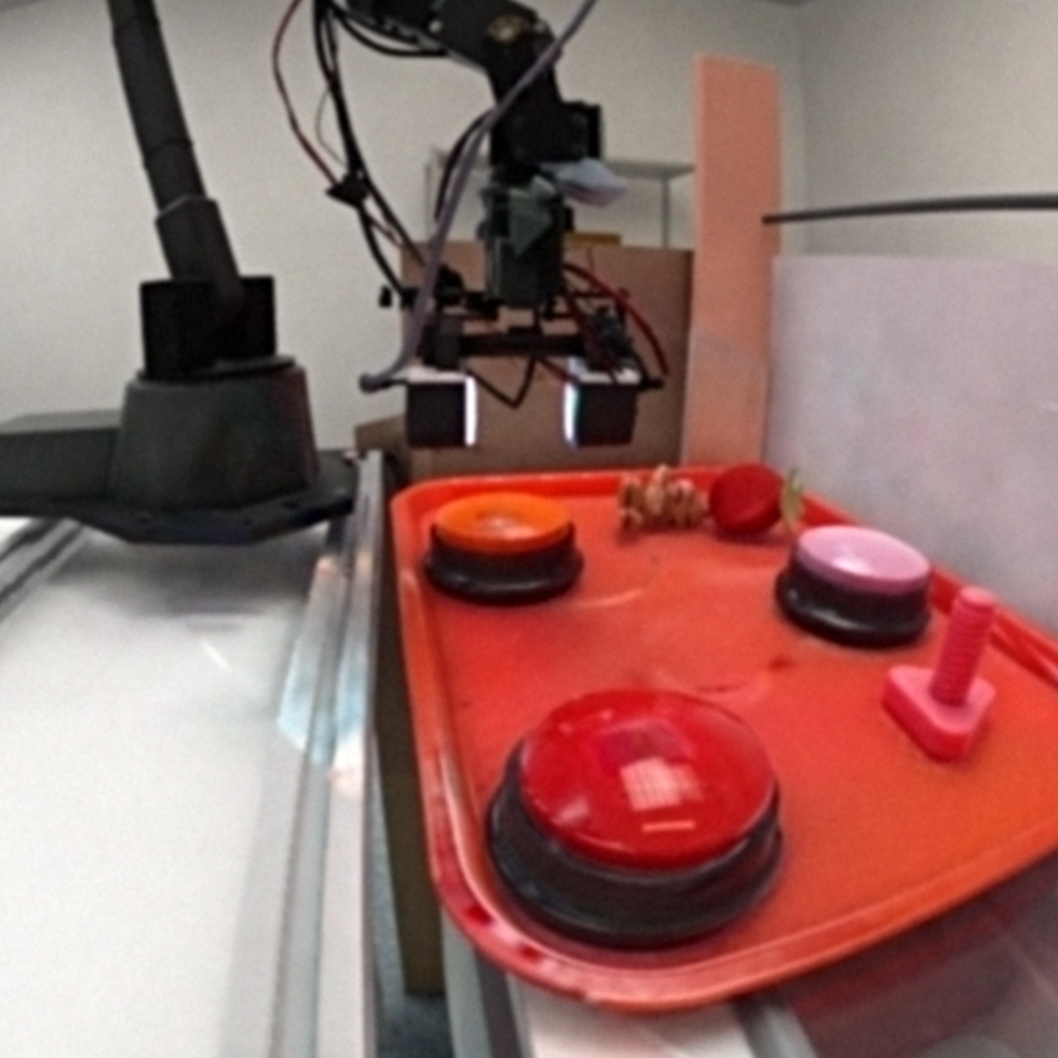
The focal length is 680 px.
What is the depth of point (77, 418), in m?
0.356
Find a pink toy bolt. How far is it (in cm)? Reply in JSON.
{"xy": [952, 718], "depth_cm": 19.7}
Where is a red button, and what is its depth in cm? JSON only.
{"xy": [567, 820], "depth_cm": 15.0}
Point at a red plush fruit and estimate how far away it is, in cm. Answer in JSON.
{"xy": [757, 500], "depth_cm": 39.7}
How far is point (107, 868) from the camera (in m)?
0.160
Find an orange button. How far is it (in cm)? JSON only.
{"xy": [488, 539], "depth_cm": 33.0}
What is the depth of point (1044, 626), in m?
0.259
